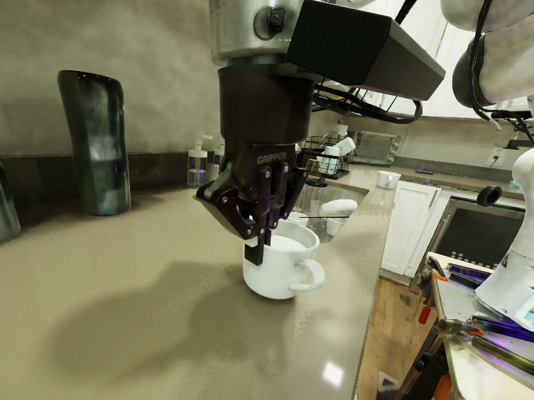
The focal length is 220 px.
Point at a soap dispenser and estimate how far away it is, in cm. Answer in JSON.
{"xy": [197, 170], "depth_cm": 70.1}
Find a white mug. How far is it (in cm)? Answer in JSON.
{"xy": [279, 259], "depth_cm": 22.8}
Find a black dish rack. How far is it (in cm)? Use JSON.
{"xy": [308, 152], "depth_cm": 116.5}
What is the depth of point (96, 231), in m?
0.393
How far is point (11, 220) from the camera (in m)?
0.341
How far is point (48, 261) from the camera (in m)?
0.304
